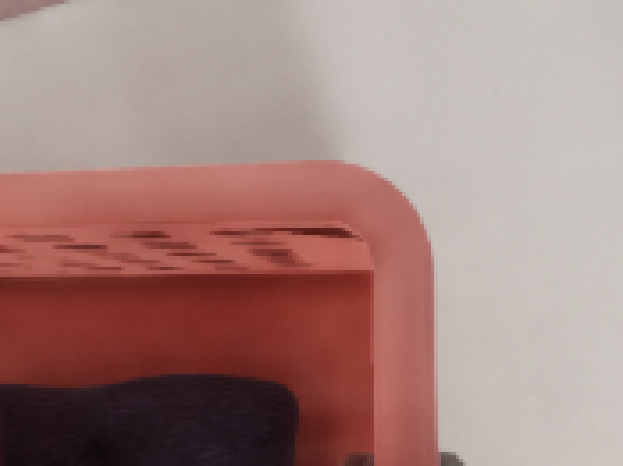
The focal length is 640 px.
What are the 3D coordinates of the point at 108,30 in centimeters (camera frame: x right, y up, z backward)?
(-7.4, 7.9, -25.5)

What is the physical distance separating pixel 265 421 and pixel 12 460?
53 millimetres

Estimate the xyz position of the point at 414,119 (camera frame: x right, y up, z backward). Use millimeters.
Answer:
(41, 43, -233)

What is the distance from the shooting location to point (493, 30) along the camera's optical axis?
0.234m

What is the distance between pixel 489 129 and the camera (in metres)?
0.228

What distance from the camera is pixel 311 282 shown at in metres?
0.184

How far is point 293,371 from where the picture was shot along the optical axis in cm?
18.3

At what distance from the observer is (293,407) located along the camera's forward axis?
0.517 feet

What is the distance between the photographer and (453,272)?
223 mm

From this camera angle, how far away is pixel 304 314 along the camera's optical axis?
0.184m

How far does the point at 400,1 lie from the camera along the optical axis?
0.789ft

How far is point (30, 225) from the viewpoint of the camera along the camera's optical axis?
108 millimetres

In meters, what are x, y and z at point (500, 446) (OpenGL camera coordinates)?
(0.066, -0.071, -0.213)
